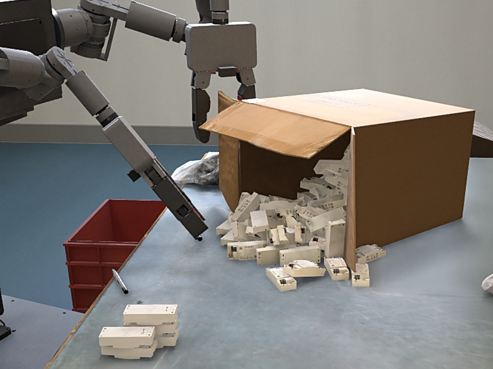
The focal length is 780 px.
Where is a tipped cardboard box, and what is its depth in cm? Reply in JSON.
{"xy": [398, 185], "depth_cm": 182.9}
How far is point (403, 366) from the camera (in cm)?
136.3
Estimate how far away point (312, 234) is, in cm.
178.5
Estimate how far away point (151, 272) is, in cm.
172.3
